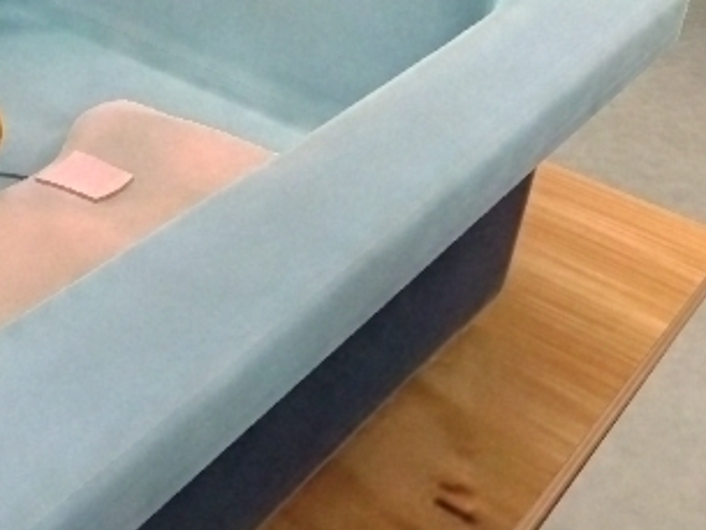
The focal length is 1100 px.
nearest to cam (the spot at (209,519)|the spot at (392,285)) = spot at (392,285)
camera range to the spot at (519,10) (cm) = 21
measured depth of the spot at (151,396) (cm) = 12
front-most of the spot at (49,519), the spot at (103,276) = spot at (49,519)
